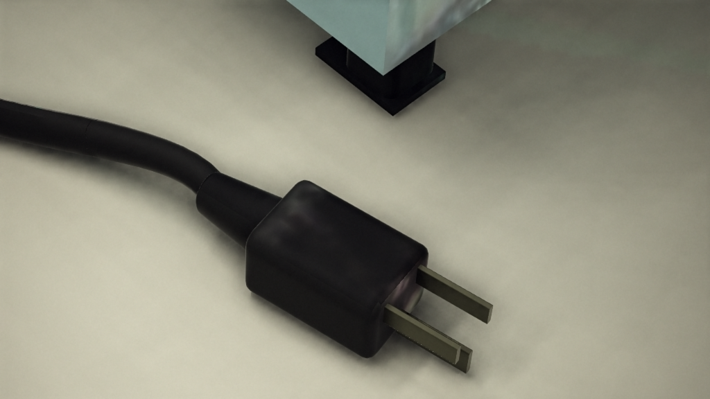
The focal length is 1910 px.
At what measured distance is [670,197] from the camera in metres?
0.443

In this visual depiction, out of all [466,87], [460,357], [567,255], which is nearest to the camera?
[460,357]

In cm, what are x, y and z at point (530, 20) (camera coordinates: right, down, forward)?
(4.4, -4.5, 47.7)

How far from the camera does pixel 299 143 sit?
0.448m

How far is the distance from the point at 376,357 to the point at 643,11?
0.127m

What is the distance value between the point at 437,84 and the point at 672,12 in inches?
2.59

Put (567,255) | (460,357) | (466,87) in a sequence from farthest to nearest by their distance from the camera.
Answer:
(466,87)
(567,255)
(460,357)

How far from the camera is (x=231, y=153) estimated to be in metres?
0.445

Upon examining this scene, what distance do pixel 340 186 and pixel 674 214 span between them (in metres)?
0.077

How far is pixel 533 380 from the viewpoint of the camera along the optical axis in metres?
0.410

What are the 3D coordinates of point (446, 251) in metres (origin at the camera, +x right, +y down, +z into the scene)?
(0.020, 0.012, 0.430)

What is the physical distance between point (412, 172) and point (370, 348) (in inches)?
2.19

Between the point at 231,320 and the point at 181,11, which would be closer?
the point at 231,320

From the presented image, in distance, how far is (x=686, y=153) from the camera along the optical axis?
1.484 feet

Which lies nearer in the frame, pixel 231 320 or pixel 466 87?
pixel 231 320

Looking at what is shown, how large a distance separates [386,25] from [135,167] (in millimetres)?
73

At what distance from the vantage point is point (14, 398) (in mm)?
400

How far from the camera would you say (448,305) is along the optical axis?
1.381 feet

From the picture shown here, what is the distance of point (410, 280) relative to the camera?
404 mm

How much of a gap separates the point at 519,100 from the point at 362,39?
0.058 m

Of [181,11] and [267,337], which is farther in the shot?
[181,11]

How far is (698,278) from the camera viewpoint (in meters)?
0.429

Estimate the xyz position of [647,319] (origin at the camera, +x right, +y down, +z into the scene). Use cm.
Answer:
(6.4, 2.6, 42.1)
